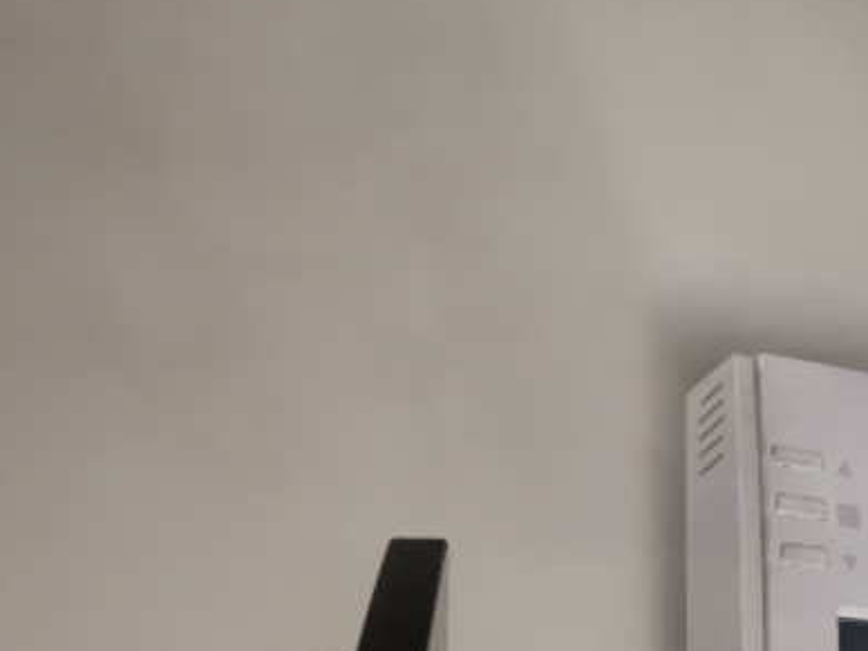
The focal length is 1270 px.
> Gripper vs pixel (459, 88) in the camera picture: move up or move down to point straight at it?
In the picture, up.
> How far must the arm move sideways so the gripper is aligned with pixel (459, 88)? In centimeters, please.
5 centimeters left to line up with pixel (459, 88).
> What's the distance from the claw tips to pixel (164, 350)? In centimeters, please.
The gap is 13 centimeters.
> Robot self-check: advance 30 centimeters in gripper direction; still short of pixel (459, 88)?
no
